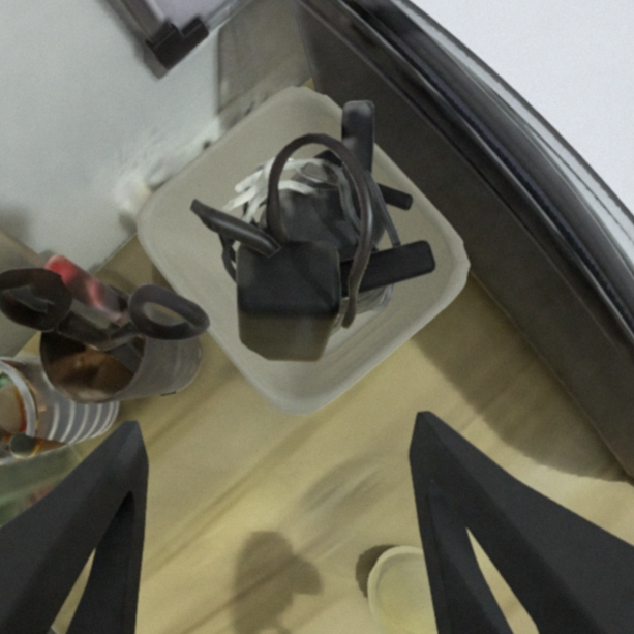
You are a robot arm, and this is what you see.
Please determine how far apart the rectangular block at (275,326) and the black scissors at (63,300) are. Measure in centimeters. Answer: It comes to 9.3 centimeters.
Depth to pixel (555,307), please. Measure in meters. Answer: It's roughly 0.227 meters from the lens.
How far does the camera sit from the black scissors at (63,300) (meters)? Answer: The black scissors at (63,300) sits about 0.210 meters away.
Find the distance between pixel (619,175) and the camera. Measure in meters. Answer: 0.169 meters.
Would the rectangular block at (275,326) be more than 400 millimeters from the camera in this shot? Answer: No
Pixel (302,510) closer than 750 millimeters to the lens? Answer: Yes
